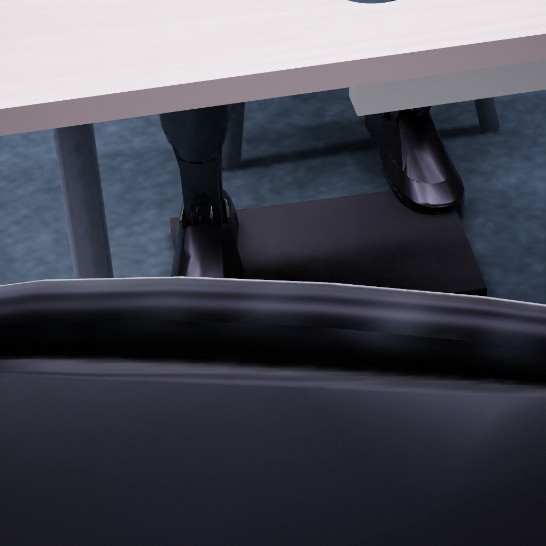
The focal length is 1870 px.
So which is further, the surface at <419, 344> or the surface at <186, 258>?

The surface at <186, 258>.

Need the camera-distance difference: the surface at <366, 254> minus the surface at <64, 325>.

The surface at <366, 254> is 135.7 cm farther back.

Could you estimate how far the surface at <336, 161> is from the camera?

Roughly 206.6 cm from the viewpoint.

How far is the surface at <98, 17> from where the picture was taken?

104.3 cm.

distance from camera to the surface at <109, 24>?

Its depth is about 103.5 cm.

